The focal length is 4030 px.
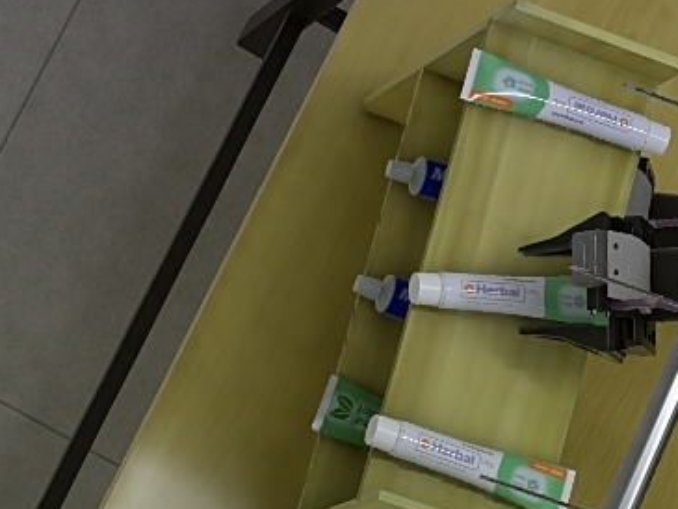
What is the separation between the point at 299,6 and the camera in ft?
13.565

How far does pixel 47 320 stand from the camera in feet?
13.836

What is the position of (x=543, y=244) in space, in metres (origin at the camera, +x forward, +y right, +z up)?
(3.119, 0.158, 0.008)

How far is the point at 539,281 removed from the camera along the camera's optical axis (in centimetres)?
317.2

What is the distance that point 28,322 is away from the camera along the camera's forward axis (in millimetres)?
4211

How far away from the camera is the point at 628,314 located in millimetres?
3075

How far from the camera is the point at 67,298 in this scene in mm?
4228

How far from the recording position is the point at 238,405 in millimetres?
3467

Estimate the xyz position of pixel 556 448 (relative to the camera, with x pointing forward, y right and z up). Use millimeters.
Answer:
(3174, 172, -153)

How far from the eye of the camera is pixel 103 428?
421.6 centimetres

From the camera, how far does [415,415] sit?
10.313ft
